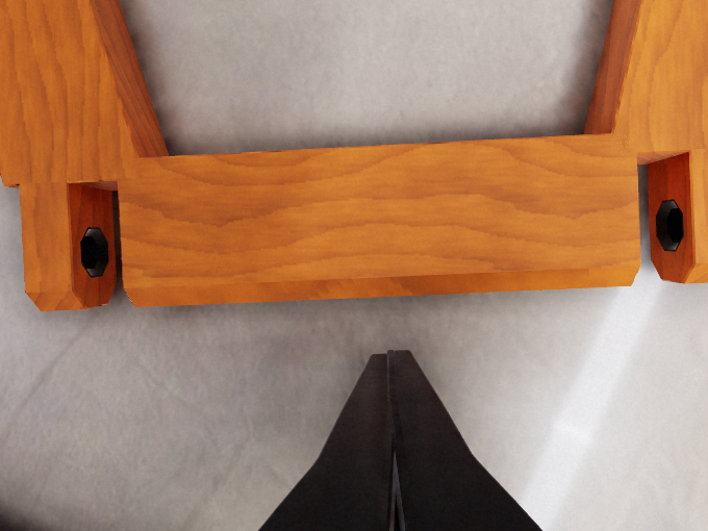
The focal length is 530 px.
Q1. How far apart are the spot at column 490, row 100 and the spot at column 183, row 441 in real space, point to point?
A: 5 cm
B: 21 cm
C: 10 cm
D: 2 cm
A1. C

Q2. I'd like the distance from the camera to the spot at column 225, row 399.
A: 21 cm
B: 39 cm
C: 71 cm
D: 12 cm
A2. D

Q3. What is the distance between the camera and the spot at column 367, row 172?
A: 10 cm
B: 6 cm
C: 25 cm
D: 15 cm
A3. A

